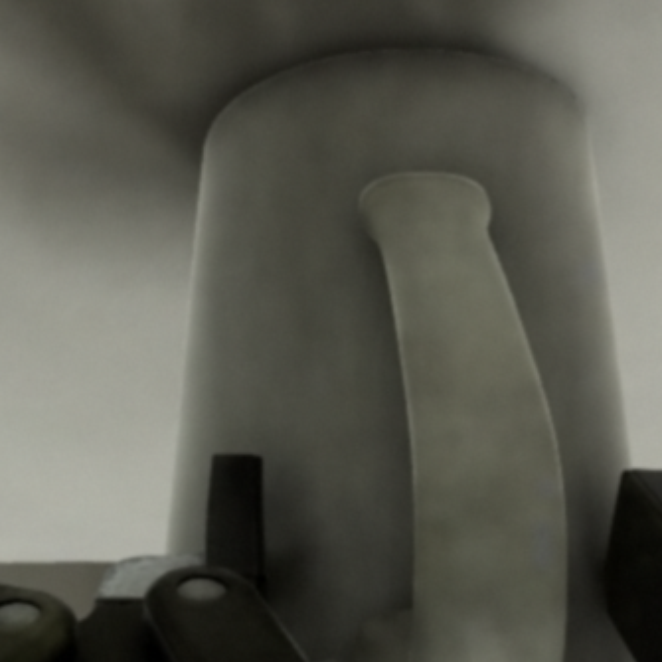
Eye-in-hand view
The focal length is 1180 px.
<question>For my depth test, please say which of pixel (x=8, y=372) and pixel (x=36, y=85) is the farther object.</question>
<answer>Pixel (x=8, y=372)</answer>
<question>What's the camera-distance offset of pixel (x=332, y=198) beyond pixel (x=273, y=625)?</question>
<answer>Roughly 2.8 inches</answer>
<question>Give the depth of pixel (x=28, y=433) relative to the camera.</question>
<answer>Roughly 16.9 inches</answer>
<question>Estimate the true distance between pixel (x=36, y=85) and pixel (x=8, y=372).</question>
<answer>Roughly 6.7 inches</answer>
<question>Tell me the distance between pixel (x=273, y=625) and pixel (x=332, y=198).</question>
<answer>Roughly 3.4 inches</answer>
